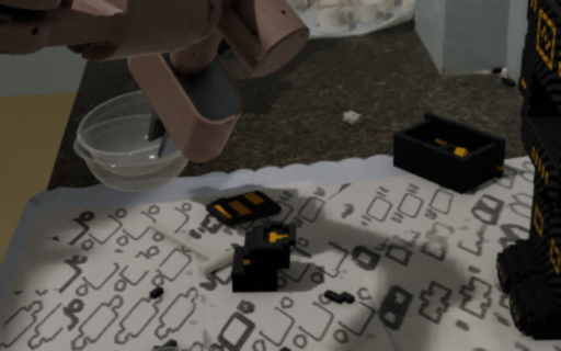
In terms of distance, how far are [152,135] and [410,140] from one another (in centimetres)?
31.2

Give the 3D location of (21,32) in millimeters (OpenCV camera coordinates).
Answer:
(-145, -80, 524)

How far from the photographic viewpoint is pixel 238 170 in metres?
1.18

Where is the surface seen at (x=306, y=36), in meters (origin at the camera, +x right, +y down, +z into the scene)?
(0.021, -0.115, 0.772)

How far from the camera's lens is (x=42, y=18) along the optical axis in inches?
21.32

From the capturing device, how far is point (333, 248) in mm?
1002

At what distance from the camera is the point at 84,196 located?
3.713 feet

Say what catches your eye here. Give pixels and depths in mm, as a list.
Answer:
- clear bowl (116, 179): 1103 mm
- black box (459, 177): 1094 mm
- white scalloped sheet (240, 178): 1161 mm

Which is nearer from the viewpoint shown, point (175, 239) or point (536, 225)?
point (536, 225)

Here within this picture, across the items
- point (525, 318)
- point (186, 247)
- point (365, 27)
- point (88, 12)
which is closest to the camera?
point (88, 12)

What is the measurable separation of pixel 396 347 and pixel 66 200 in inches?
18.74

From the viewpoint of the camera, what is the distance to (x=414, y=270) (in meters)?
0.96

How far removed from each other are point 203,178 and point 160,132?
0.12m

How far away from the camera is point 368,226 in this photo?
3.415 ft

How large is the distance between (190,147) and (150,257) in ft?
0.45

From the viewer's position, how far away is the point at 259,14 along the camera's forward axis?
2.445ft

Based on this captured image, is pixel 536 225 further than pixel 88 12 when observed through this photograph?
Yes

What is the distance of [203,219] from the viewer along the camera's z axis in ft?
3.51
